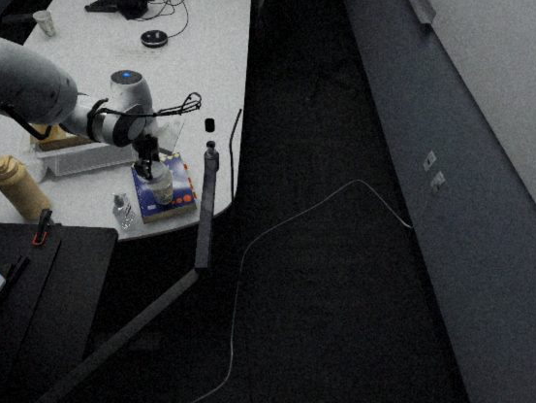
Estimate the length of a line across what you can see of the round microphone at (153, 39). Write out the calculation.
Physical size ~ 13.6 cm
Edge pixels: (140, 39), (167, 39)
Size in pixels = 167 - 140 = 27 px
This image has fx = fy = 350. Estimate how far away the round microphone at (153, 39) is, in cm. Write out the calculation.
Depth = focal length * physical size / size in pixels = 350 * 13.6 / 27 = 176.3 cm
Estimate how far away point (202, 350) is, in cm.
163.9
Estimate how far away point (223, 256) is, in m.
1.931
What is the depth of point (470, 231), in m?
1.522
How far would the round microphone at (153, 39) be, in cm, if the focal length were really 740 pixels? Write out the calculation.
Depth = focal length * physical size / size in pixels = 740 * 13.6 / 27 = 372.7 cm
